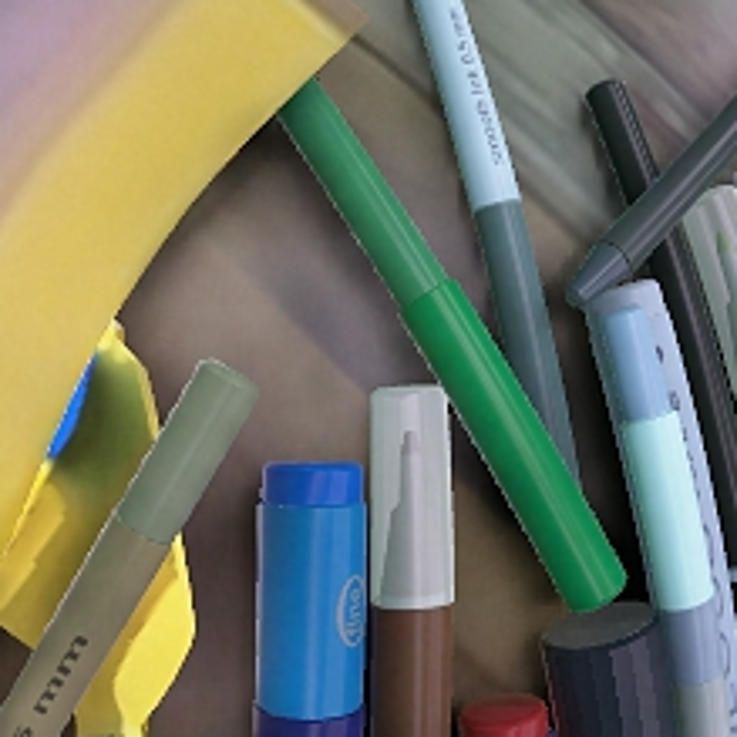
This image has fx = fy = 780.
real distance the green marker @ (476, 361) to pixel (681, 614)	5 cm
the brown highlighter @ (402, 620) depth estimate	11 cm
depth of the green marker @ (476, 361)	11 cm
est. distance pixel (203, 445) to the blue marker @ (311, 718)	4 cm
